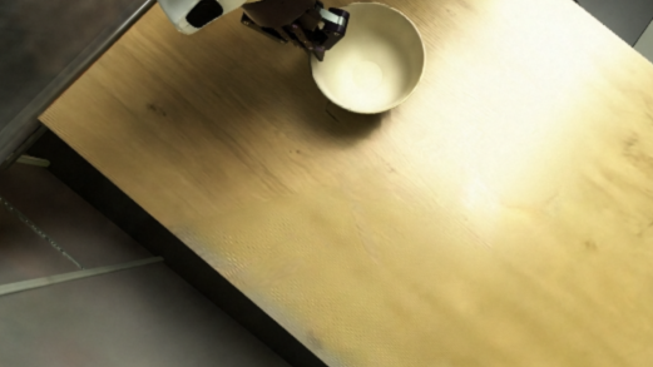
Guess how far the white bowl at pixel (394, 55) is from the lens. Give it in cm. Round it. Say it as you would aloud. fifty-five centimetres
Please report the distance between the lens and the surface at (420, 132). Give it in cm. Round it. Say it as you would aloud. fifty-six centimetres
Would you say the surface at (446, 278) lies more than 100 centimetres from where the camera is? nope
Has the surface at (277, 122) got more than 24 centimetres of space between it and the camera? yep
